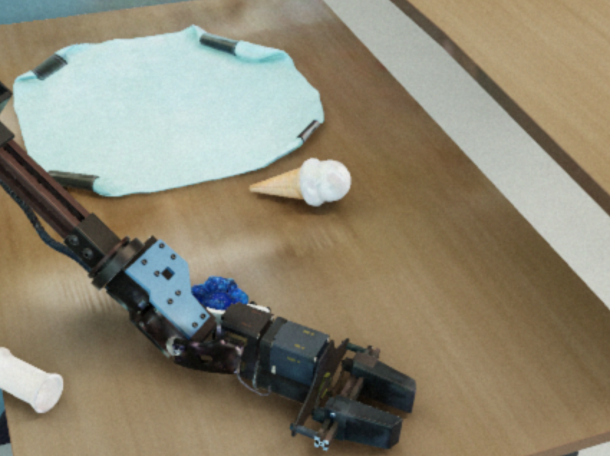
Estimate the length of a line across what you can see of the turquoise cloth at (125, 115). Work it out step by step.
Real size ≈ 31.1 cm
Endpoints: (21, 133), (311, 85)
Size in pixels = √((311 − 21)² + (133 − 85)²) = 294 px
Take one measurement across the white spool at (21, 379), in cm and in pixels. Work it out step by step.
Real size ≈ 2.4 cm
Endpoints: (13, 395), (29, 364)
Size in pixels = √((29 − 13)² + (395 − 364)²) = 35 px
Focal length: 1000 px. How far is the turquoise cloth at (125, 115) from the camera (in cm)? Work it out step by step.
Depth = focal length × real size ÷ size in pixels = 1000 × 31.1 ÷ 294 = 105.8 cm
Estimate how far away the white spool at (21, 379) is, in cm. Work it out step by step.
Depth = focal length × real size ÷ size in pixels = 1000 × 2.4 ÷ 35 = 68.6 cm
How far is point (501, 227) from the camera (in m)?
0.896
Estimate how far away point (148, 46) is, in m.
1.161
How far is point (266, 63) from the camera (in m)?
1.135
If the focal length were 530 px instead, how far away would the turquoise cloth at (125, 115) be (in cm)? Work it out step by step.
Depth = focal length × real size ÷ size in pixels = 530 × 31.1 ÷ 294 = 56.1 cm
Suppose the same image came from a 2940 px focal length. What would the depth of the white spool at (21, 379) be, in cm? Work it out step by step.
Depth = focal length × real size ÷ size in pixels = 2940 × 2.4 ÷ 35 = 201.6 cm
